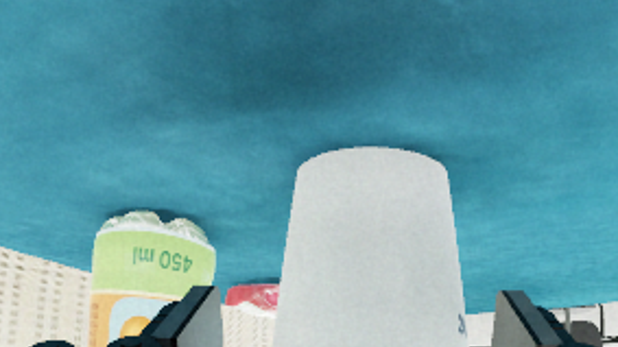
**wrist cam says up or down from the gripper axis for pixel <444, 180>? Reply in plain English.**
Needs to go up.

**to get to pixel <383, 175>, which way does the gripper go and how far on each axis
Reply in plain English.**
Should be 0.8 cm right, 3.8 cm up and 1.8 cm forward.

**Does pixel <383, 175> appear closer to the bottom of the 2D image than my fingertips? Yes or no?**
No.

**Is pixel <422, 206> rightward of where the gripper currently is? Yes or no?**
Yes.

